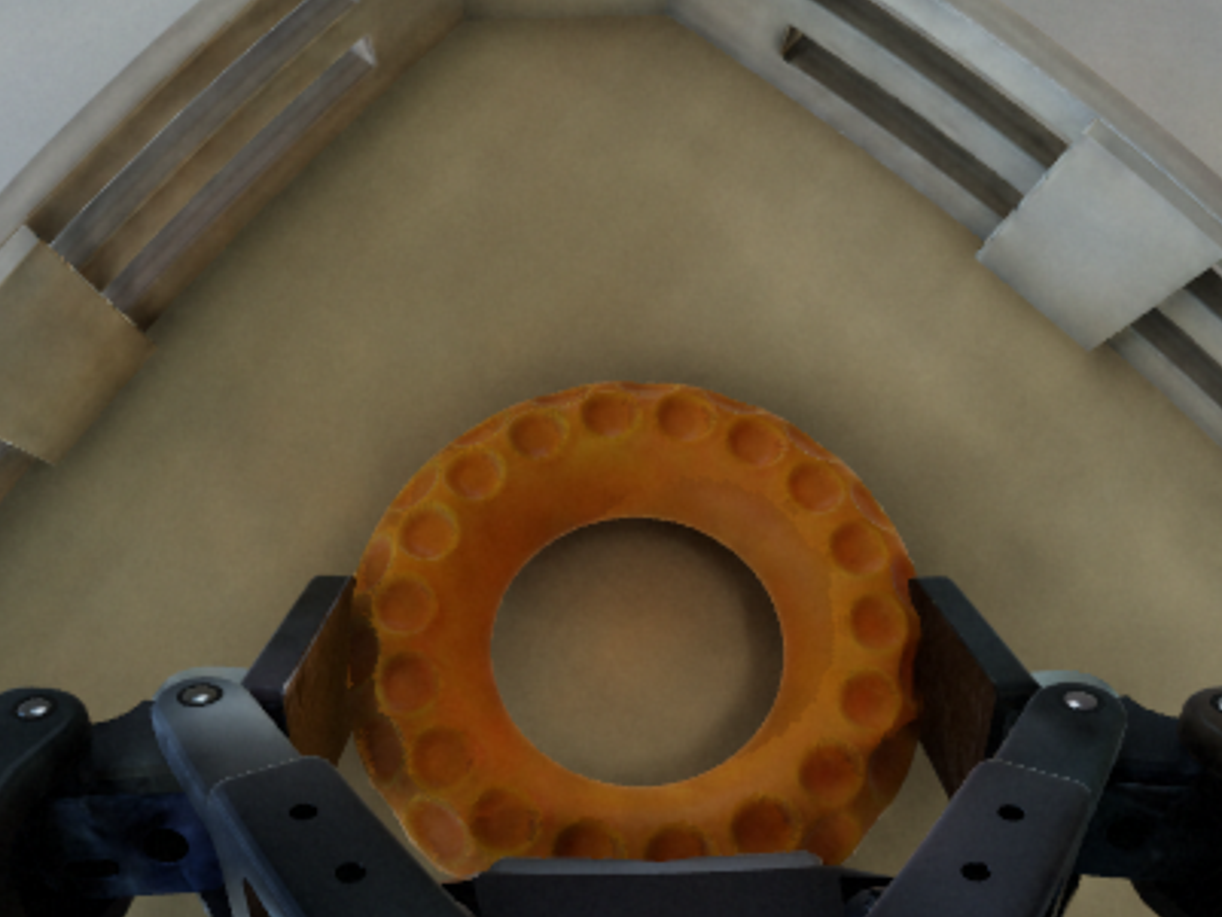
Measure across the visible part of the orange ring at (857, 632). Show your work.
Physical size ≈ 8.2 cm
Edge pixels: (350, 634), (920, 616)
Apparent size = sqrt((920 - 350)^2 + (634 - 616)^2) = 570 px
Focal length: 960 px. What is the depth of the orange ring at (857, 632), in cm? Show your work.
Distance from the camera = focal length * physical size / apparent size = 960 * 8.2 / 570 = 13.8 cm
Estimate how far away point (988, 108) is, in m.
0.160
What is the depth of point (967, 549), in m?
0.168
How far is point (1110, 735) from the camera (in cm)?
8.8
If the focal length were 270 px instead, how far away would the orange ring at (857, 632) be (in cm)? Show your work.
Distance from the camera = focal length * physical size / apparent size = 270 * 8.2 / 570 = 3.9 cm
